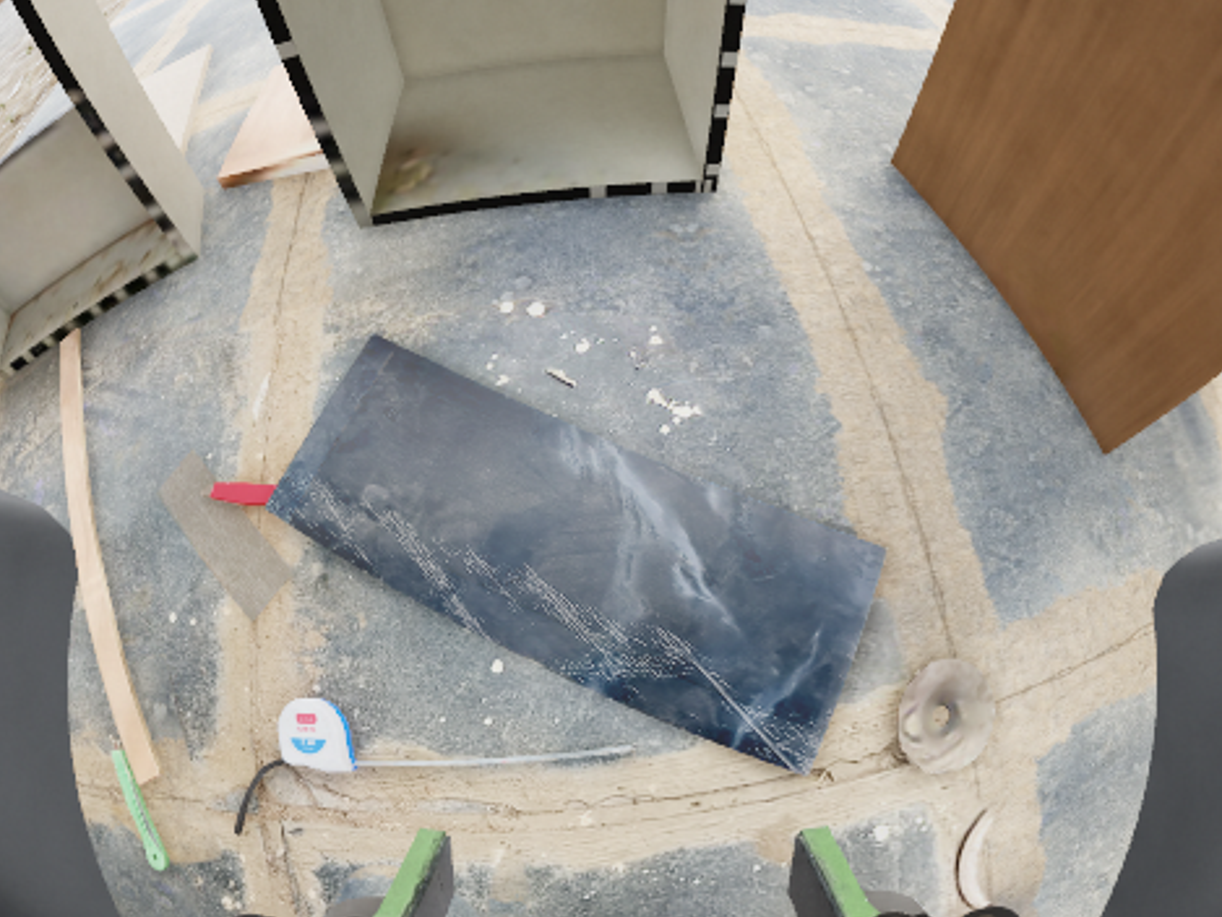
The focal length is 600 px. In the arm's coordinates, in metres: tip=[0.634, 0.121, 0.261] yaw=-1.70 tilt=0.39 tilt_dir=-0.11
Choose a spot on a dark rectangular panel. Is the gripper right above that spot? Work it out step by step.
Dark rectangular panel: at (457, 522)
Where the gripper would land: (619, 743)
Gap right in the picture: about -0.137 m
Gap up in the picture: about 0.180 m
Picture right, in the arm's axes = (cos(yaw), sin(yaw)) = (cos(-1.70), sin(-1.70)) = (-0.129, -0.992)
Picture up, in the arm's axes = (-sin(yaw), cos(yaw)) = (0.992, -0.129)
Move = gap right * picture right + gap up * picture up = -0.137 * (-0.129, -0.992) + 0.180 * (0.992, -0.129) = (0.196, 0.113) m
Target = tip + move = (0.634, 0.121) + (0.196, 0.113) = (0.830, 0.234) m
Distance to move = sqrt(0.196^2 + 0.113^2) = 0.226 m
Lined up (within 0.02 m)? 0.226 >= 0.02, so no
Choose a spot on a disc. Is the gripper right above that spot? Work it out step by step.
Disc: at (973, 717)
Where the gripper would land: (619, 743)
Gap right in the picture: about 0.303 m
Gap up in the picture: about -0.009 m, after correcting for the viewing angle (in raw pixels, the point is above the landing spot)
Picture right, in the arm's axes = (cos(yaw), sin(yaw)) = (cos(-1.70), sin(-1.70)) = (-0.129, -0.992)
Picture up, in the arm's axes = (-sin(yaw), cos(yaw)) = (0.992, -0.129)
Move = gap right * picture right + gap up * picture up = 0.303 * (-0.129, -0.992) + (-0.009) * (0.992, -0.129) = (-0.048, -0.299) m
Target = tip + move = (0.634, 0.121) + (-0.048, -0.299) = (0.586, -0.178) m
Distance to move = sqrt((-0.048)^2 + (-0.299)^2) = 0.303 m
Lined up (within 0.02 m)? 0.303 >= 0.02, so no
